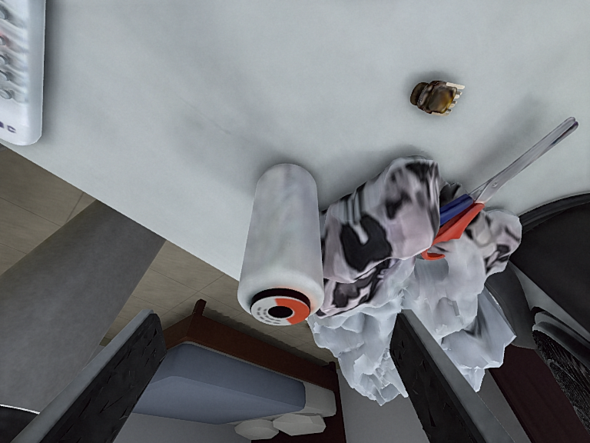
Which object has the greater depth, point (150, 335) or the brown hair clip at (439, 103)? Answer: The brown hair clip at (439, 103)
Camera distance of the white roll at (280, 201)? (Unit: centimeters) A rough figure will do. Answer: 13 centimeters
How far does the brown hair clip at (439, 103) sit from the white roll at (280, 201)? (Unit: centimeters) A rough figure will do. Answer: 11 centimeters
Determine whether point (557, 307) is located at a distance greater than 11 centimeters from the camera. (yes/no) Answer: Yes
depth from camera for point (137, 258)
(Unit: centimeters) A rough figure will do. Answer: 40 centimeters
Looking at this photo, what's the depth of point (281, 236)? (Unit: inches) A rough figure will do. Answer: 4 inches
